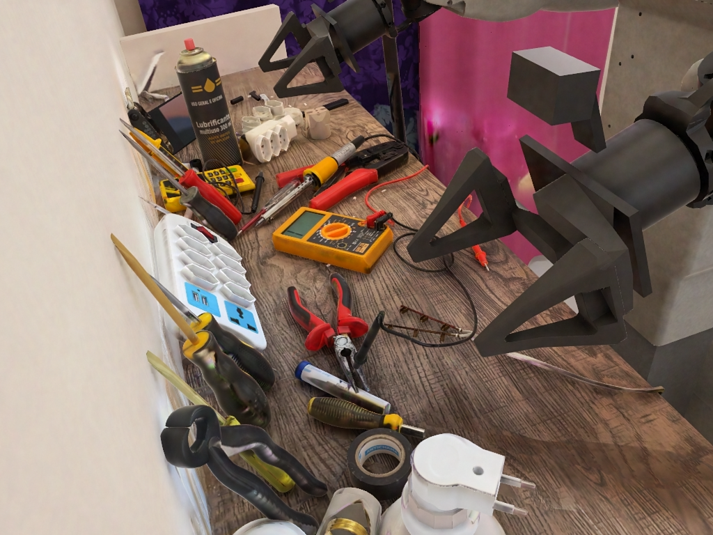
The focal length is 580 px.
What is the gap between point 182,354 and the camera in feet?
1.813

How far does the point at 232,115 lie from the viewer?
1.052m

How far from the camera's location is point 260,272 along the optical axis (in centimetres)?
66.1

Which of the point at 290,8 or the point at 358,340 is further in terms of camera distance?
the point at 290,8

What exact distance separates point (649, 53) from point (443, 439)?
51.9cm

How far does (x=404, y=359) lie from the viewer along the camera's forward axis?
1.744 feet

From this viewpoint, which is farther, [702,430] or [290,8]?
[290,8]

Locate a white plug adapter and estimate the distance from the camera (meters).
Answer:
(261, 141), 0.858 meters

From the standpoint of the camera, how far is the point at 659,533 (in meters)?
0.385

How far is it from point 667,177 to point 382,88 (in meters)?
1.310

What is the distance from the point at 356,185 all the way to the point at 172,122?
37.4cm

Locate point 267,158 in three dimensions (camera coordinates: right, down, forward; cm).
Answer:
(-13.5, -16.5, 88.5)

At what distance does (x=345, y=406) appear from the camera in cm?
46.8

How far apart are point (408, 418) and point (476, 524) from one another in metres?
0.149

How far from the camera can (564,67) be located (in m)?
0.276

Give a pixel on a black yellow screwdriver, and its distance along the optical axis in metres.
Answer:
(255, 408), 0.455 metres

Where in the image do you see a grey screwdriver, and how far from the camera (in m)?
[202,208], 0.673 m

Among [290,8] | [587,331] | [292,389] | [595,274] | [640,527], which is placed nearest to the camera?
[595,274]

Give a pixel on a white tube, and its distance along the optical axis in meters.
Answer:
[326, 386], 0.498 meters

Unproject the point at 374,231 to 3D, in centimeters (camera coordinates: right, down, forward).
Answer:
(2.0, -4.1, 66.4)

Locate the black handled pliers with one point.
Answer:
[266, 501]

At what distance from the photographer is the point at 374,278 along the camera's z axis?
0.632 m
